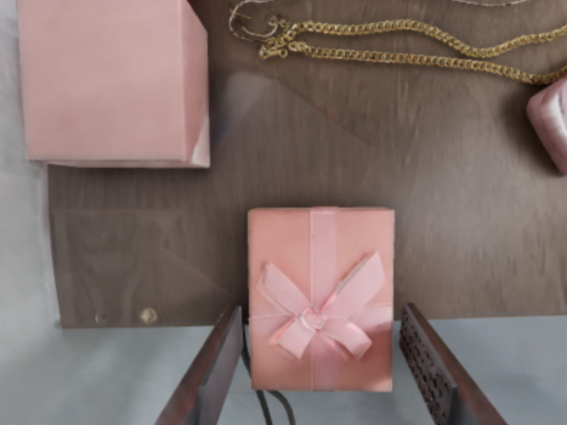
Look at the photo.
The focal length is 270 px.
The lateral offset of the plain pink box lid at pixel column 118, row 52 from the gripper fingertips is 9.1 cm left.
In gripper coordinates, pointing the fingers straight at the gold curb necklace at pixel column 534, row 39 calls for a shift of 11.6 cm right and 14.8 cm up.
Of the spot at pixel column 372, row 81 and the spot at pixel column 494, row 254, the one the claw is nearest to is the spot at pixel column 494, row 254.
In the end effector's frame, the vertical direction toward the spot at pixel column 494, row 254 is up.
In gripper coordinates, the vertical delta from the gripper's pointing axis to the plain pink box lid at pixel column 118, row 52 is 13.1 cm up.
